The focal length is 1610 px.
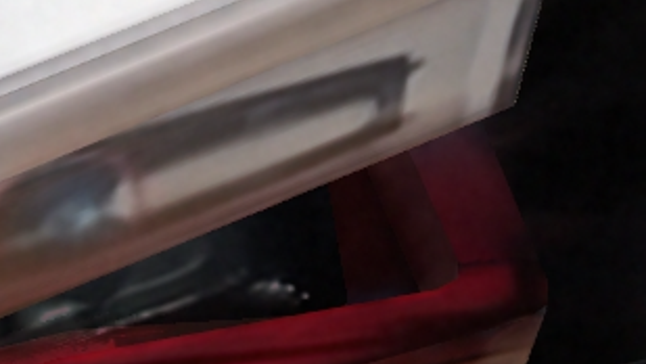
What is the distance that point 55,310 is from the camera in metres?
0.728

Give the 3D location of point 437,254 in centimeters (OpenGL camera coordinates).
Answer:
(5.3, -3.4, -75.3)

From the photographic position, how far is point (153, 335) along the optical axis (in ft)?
2.441

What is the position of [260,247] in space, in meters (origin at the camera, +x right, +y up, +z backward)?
(-0.029, -0.031, -0.752)

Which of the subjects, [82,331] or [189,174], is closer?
[189,174]

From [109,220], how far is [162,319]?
38.0cm

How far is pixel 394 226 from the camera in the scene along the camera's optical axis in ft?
2.682

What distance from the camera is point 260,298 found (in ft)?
2.432

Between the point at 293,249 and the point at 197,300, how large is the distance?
51 millimetres

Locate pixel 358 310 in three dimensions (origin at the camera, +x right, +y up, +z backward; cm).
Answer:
(1.6, -5.7, -71.1)

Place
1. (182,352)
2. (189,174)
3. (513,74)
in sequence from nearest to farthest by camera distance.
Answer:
(189,174) → (513,74) → (182,352)

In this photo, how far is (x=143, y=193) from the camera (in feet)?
1.156

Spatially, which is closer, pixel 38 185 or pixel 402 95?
pixel 38 185

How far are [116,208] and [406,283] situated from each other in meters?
0.467

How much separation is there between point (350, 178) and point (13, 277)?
482 millimetres

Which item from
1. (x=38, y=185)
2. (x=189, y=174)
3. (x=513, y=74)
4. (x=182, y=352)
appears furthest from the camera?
(x=182, y=352)

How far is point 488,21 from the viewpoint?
356 mm

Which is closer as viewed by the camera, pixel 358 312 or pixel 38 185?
pixel 38 185

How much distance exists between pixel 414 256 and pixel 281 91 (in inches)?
18.15

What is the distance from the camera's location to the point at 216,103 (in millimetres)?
333

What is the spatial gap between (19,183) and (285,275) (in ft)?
1.397

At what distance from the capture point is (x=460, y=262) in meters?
0.723

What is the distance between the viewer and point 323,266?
0.749 m
